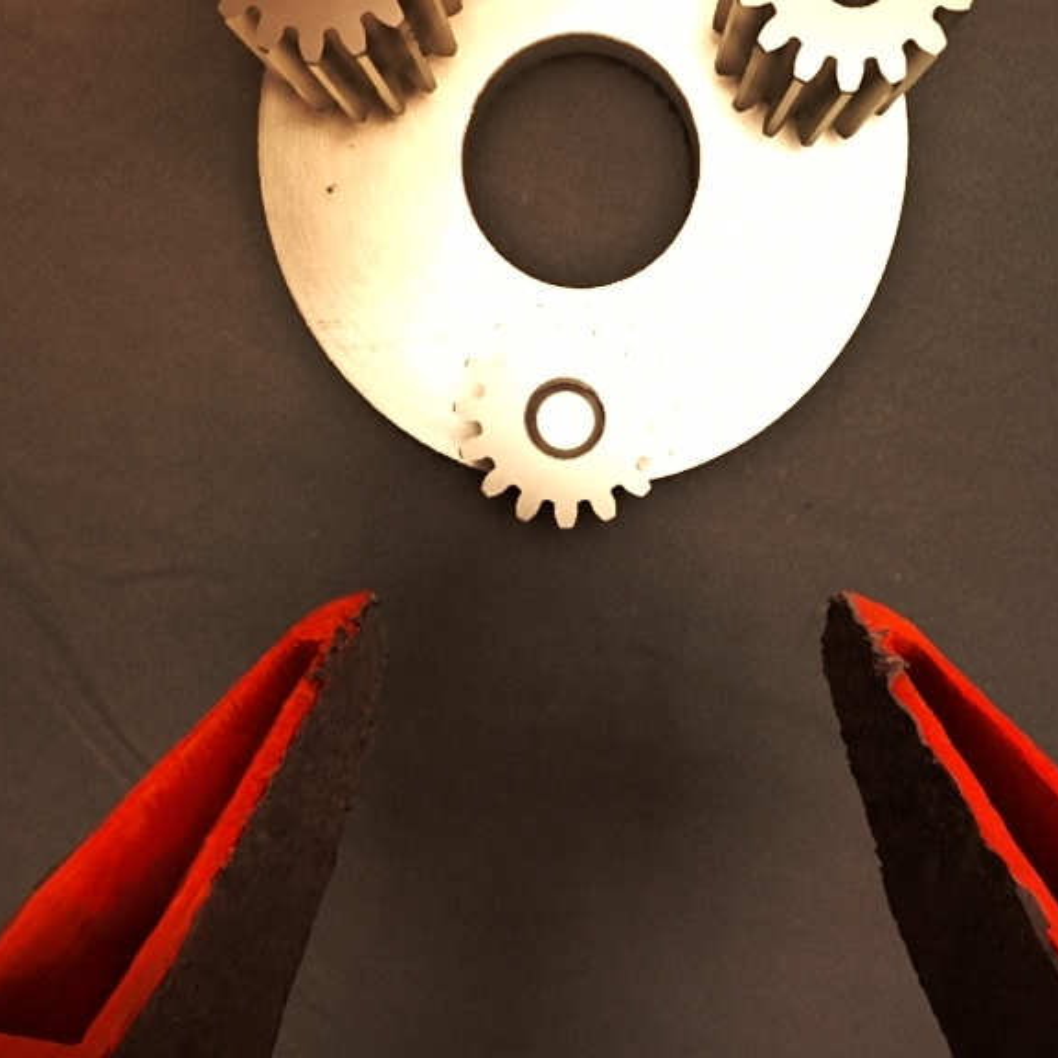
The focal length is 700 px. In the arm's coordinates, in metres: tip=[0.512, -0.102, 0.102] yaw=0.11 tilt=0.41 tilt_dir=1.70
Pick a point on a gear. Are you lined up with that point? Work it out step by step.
Gear: pixel (619, 449)
Spot straight below the gripper: (603, 546)
Error right in the image ≈ 0.004 m
Error up in the image ≈ 0.025 m
Image right, in the arm's axes = (cos(yaw), sin(yaw)) = (cos(0.11), sin(0.11)) = (0.994, 0.110)
Image up, in the arm's axes = (-sin(yaw), cos(yaw)) = (-0.110, 0.994)
Move = error right × image right + error up × image up = 0.004 × (0.994, 0.110) + 0.025 × (-0.110, 0.994) = (0.001, 0.025) m
Goal = tip + move = (0.512, -0.102) + (0.001, 0.025) = (0.513, -0.077) m
Distance to move = √(0.001² + 0.025²) = 0.025 m
Lined up (within 0.02 m)? 0.025 ≥ 0.02, so no
